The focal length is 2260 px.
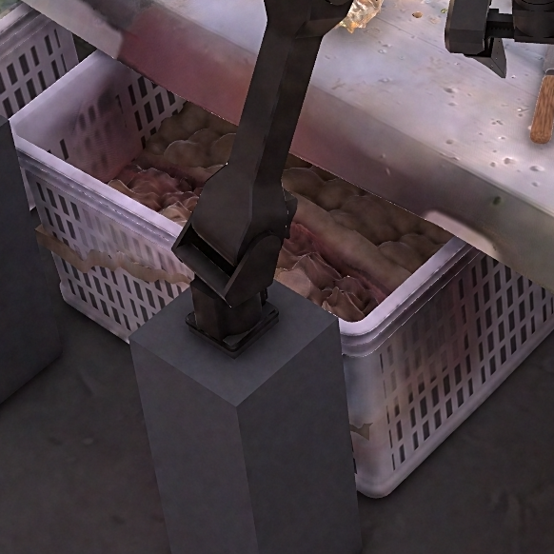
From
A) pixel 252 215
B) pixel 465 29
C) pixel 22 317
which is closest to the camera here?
pixel 252 215

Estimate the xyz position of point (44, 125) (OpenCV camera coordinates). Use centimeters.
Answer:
(-25.7, -16.8, 249.0)

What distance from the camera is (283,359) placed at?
2080 millimetres

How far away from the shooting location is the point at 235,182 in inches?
78.73

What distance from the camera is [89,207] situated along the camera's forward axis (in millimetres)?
2430

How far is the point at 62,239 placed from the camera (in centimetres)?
253.8

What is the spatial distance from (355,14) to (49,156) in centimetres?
36.1

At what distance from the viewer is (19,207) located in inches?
95.61

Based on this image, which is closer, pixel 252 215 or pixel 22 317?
pixel 252 215

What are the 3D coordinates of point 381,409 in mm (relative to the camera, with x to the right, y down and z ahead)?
(107, 136, 2312)

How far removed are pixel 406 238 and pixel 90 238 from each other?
13.67 inches

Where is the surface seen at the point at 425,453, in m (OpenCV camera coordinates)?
(0.160, 0.189, 2.426)

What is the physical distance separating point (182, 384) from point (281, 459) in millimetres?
130

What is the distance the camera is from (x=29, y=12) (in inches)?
102.78

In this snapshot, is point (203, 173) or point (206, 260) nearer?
point (206, 260)

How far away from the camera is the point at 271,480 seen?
2.15m

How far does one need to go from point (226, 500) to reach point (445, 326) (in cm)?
32.0

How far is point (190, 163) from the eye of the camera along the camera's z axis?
2602mm

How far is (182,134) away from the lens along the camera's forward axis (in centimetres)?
265.5

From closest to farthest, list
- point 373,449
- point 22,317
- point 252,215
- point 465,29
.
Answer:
point 252,215, point 465,29, point 373,449, point 22,317

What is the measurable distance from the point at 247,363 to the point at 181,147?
57.6 centimetres

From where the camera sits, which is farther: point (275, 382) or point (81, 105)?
point (81, 105)

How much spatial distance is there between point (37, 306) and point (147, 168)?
9.06 inches
